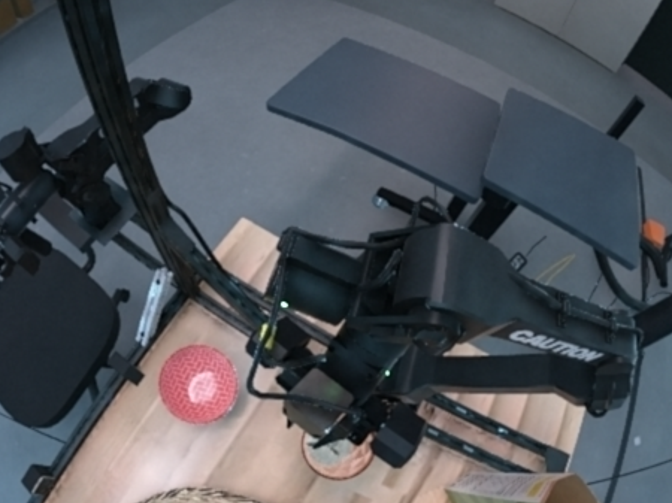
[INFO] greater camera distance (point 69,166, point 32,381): Point 32,381.
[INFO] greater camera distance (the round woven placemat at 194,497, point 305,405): The round woven placemat at 194,497.
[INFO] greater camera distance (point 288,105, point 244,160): Point 244,160.
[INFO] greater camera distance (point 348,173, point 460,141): Point 348,173.
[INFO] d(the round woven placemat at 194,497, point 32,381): 67.0cm.
